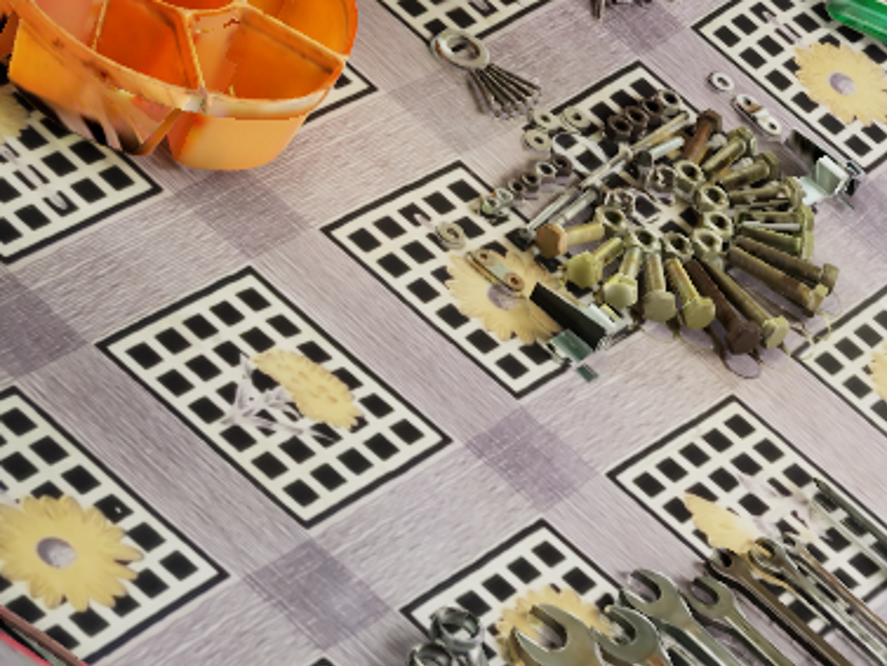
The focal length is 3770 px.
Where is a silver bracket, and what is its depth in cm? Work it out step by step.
Position in the image: (575, 340)
Opposite edges: (536, 284), (599, 348)
Apparent size = sqrt((599 - 536)^2 + (348 - 284)^2) = 90 px
Real size: about 4.6 cm
Distance = focal length * real size / apparent size = 3770 * 4.6 / 90 = 192.7 cm
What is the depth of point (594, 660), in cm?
175.1
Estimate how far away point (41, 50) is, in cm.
181.5
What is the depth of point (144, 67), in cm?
186.9
